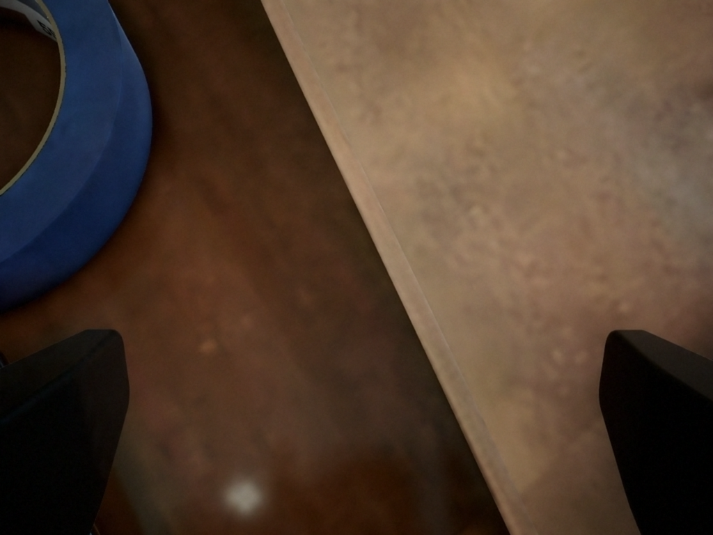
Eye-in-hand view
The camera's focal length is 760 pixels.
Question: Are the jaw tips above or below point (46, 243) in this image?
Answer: Below.

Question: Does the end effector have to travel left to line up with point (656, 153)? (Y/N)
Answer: N.

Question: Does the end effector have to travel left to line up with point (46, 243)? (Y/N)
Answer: Y.

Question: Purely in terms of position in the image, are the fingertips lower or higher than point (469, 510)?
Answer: Higher.

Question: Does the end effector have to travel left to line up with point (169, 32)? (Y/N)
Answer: Y.

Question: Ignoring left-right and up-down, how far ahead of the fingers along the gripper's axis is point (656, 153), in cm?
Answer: 11.7 cm.

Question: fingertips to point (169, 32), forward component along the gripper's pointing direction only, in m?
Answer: 0.151 m.

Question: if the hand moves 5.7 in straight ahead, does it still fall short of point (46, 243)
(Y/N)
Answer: N.

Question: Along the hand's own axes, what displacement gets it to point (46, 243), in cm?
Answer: Left by 7.5 cm, then down by 1.6 cm, then forward by 8.7 cm.

